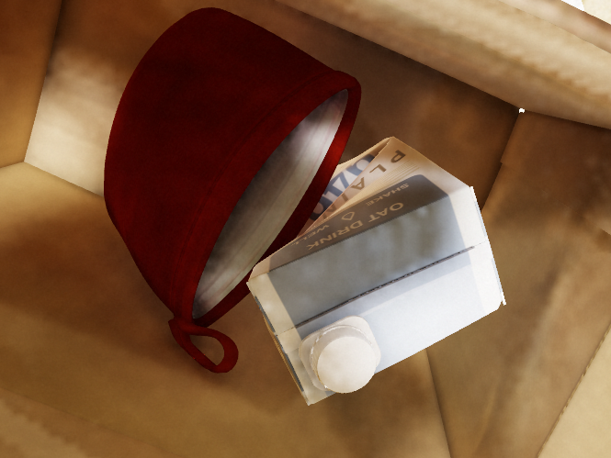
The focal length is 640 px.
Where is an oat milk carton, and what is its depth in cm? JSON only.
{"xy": [419, 278], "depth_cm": 25.5}
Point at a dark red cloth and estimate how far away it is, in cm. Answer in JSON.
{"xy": [245, 126], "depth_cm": 28.6}
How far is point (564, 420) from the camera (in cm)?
21.8
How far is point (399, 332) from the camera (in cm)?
26.0
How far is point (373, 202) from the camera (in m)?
0.27
